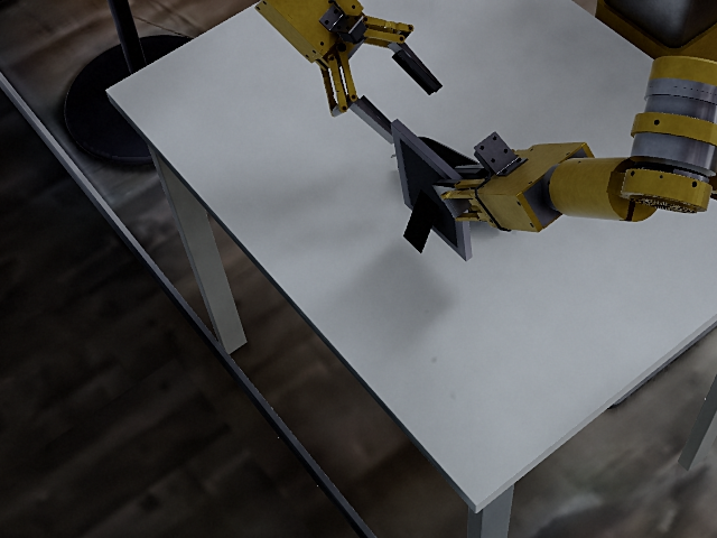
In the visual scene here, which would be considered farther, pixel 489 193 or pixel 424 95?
pixel 424 95

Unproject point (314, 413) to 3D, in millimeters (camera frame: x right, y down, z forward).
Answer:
(-86, 278, 2045)

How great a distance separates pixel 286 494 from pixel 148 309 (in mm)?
515

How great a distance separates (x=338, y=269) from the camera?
52.02 inches

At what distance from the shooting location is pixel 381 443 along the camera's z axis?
78.76 inches

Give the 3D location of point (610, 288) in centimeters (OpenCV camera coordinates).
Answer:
(30.2, 2.4, 127.8)

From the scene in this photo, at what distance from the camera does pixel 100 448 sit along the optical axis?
203.5 cm

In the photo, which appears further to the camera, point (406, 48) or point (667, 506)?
point (667, 506)

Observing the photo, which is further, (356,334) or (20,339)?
(20,339)

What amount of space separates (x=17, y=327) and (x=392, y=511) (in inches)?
34.80

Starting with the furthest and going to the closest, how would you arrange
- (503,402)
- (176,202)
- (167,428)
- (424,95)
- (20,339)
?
(20,339)
(167,428)
(176,202)
(424,95)
(503,402)

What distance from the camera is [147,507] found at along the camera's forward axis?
196.2 cm

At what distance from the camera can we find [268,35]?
61.45 inches

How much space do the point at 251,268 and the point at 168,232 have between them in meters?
0.22

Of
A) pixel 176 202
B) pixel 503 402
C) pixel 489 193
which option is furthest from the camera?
pixel 176 202

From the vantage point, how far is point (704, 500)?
1.90 meters

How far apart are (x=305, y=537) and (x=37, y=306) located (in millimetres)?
779

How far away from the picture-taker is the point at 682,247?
51.32 inches

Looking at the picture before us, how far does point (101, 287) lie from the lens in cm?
224.4

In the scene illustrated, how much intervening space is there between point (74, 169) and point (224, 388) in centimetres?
63.7

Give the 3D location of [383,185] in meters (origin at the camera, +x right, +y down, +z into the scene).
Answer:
(0.033, -0.110, 1.390)

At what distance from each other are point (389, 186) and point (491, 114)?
7.16 inches

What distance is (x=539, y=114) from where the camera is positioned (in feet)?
4.72
